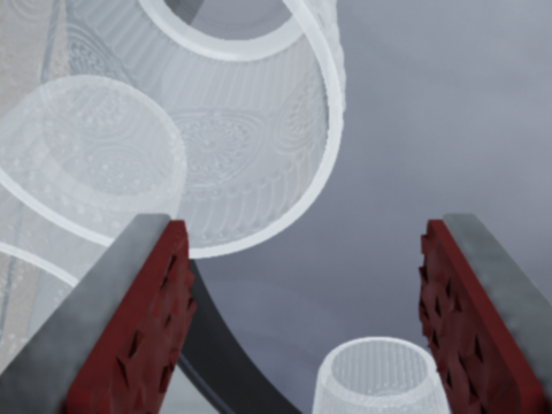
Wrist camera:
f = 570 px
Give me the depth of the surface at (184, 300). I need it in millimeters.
About 84 mm.

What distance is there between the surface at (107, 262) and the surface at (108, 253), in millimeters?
About 3 mm.

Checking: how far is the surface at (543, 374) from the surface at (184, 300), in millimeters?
About 51 mm.

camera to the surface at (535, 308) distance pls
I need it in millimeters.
About 58 mm.

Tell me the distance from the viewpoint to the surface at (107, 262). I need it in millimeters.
About 70 mm.

